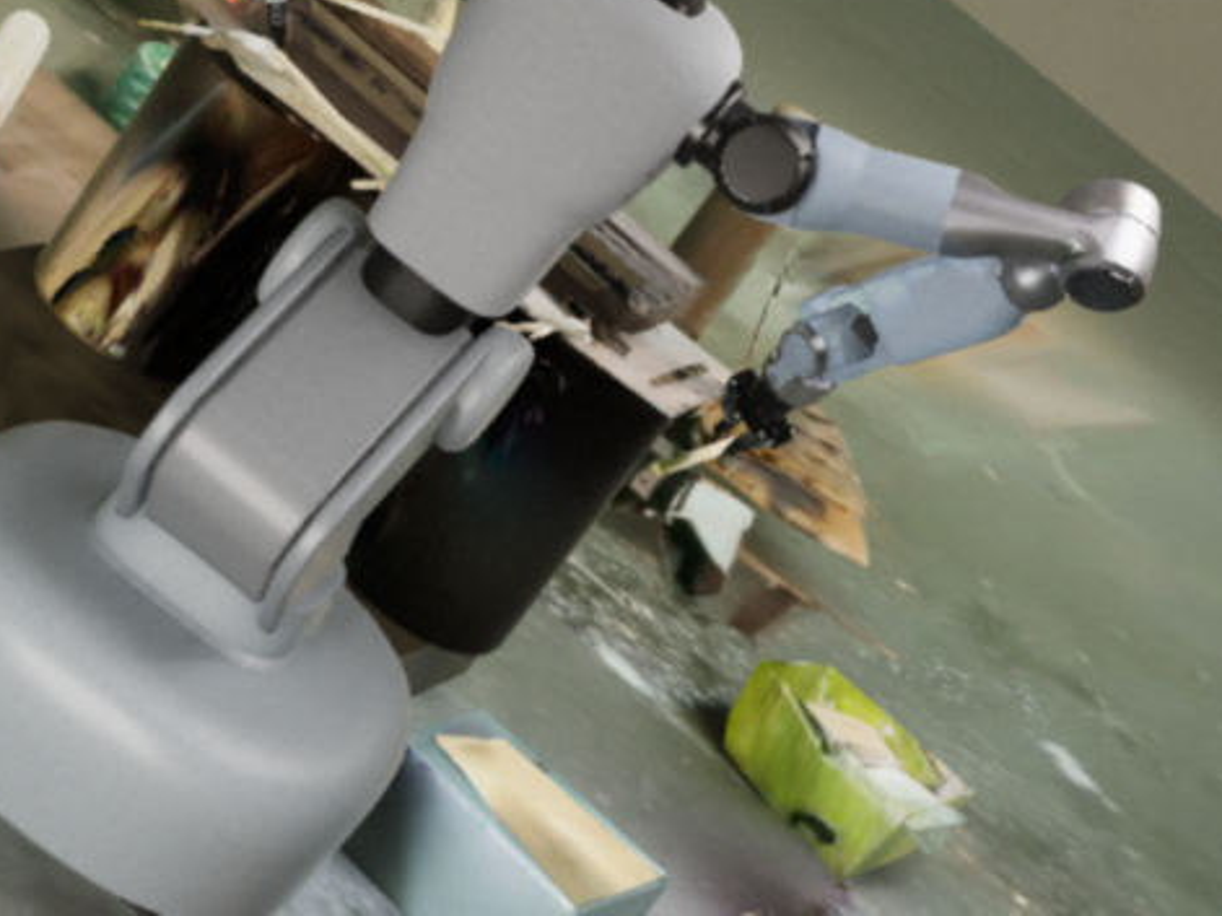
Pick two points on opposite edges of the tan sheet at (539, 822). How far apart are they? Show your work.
Actual size ≈ 26.6 cm
Opposite edges: (438, 734), (620, 893)
Size in the image = √((620 − 438)² + (893 − 734)²) = 242 px
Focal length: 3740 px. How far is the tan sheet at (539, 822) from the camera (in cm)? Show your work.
Distance from the camera = focal length × actual size / size in the image = 3740 × 26.6 / 242 = 411.1 cm
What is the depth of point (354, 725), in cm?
383.6
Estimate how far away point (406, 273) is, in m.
3.79
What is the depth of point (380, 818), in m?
4.13
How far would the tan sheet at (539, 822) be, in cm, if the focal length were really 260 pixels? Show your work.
Distance from the camera = focal length × actual size / size in the image = 260 × 26.6 / 242 = 28.6 cm
